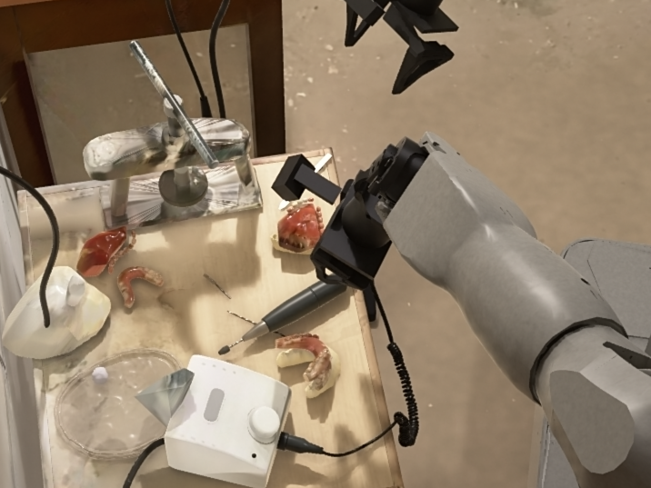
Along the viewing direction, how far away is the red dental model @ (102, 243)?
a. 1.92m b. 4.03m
a
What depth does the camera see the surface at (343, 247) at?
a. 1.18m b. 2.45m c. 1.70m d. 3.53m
c
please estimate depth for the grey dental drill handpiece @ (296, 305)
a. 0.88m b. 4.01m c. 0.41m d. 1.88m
d
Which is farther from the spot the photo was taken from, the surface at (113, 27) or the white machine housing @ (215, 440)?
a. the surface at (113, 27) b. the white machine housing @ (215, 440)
a
